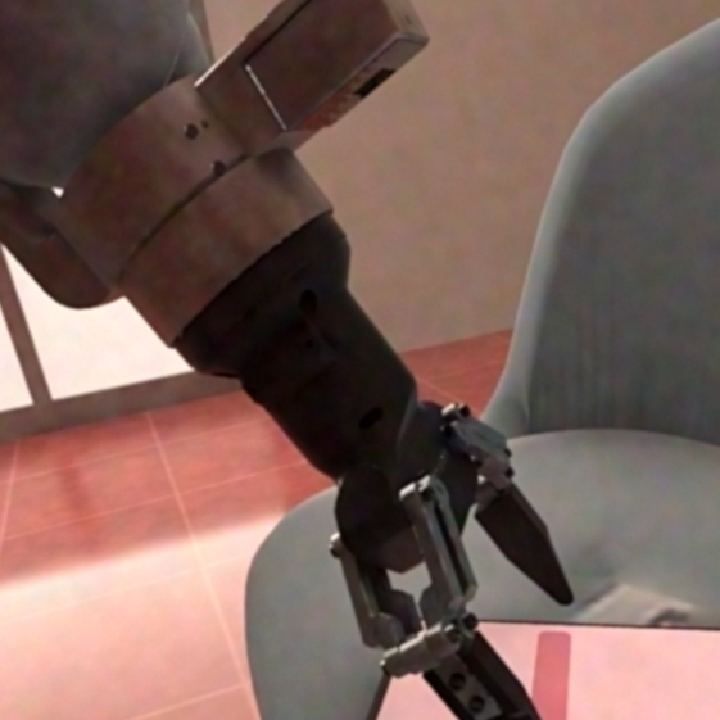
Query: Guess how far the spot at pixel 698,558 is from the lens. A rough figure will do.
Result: roughly 39 centimeters
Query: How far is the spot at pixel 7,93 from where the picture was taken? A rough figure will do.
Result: roughly 24 centimeters
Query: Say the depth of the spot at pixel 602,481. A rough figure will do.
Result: roughly 49 centimeters
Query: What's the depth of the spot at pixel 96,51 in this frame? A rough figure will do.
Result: roughly 24 centimeters
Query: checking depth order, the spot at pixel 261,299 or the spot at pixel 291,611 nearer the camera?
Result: the spot at pixel 261,299
